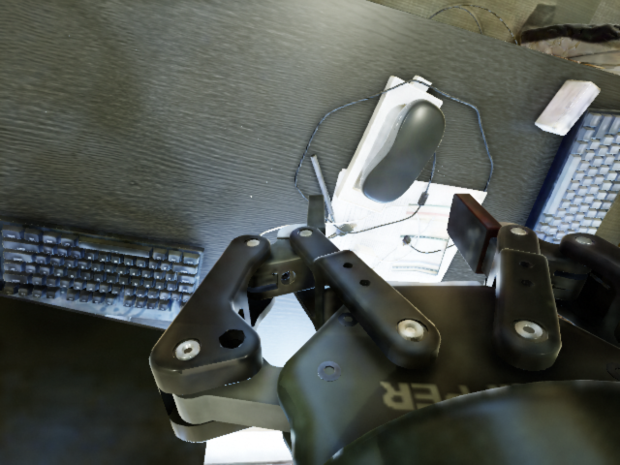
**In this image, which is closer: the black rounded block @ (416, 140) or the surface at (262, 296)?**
The surface at (262, 296).

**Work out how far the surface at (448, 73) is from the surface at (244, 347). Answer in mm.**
571 mm.

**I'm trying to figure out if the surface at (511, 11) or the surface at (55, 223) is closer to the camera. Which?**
The surface at (55, 223).

